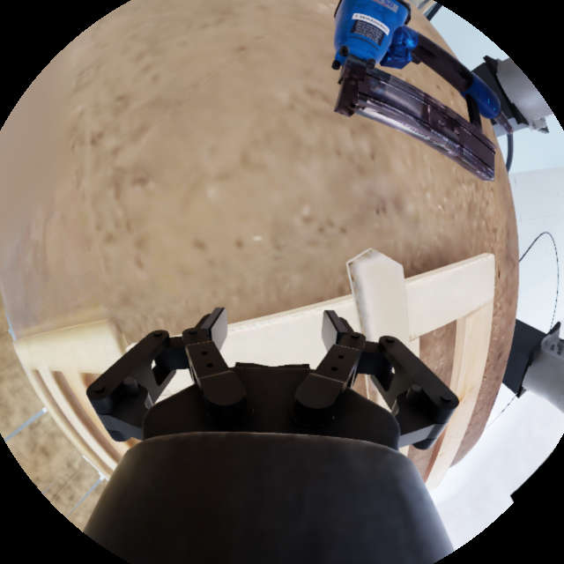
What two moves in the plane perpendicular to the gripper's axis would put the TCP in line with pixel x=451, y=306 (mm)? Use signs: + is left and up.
(-224, -20)
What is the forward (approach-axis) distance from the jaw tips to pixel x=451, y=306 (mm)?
65
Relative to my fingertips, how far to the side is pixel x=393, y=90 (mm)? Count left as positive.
-124
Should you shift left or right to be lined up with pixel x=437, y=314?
right
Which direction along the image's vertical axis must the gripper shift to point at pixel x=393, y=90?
up
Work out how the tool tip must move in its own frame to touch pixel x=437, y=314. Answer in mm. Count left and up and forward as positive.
(-201, -29, 65)
